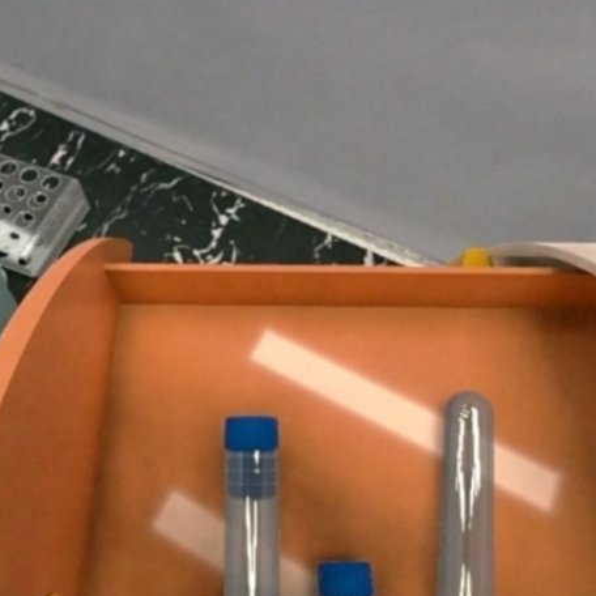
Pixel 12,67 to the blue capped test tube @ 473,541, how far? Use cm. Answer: 51.9 cm
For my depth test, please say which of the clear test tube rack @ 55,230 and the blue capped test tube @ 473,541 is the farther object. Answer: the clear test tube rack
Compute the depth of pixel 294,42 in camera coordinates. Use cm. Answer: 31.8 cm
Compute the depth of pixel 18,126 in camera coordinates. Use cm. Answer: 43.0 cm
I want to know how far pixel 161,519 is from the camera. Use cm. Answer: 12.6 cm
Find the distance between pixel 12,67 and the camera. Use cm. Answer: 44.4 cm
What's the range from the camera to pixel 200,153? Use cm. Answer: 44.0 cm
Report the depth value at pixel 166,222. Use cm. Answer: 39.6 cm
